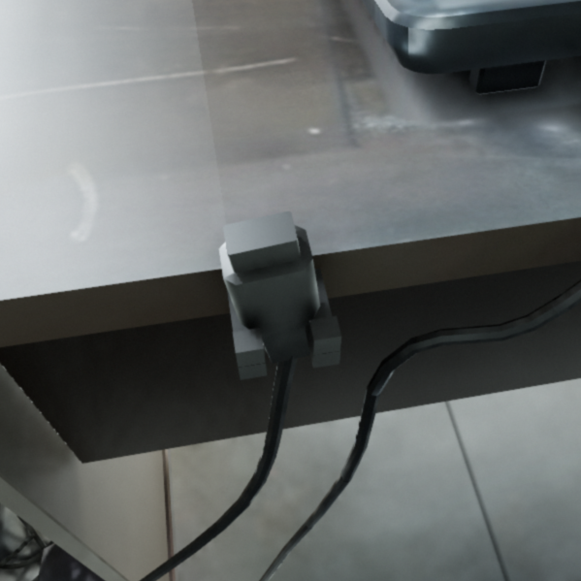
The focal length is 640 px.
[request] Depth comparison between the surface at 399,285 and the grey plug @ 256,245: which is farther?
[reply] surface at 399,285
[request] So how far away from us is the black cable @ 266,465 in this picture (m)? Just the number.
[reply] 0.283
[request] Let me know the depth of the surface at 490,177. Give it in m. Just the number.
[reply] 0.217
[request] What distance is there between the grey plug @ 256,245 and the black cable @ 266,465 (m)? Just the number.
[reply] 0.150
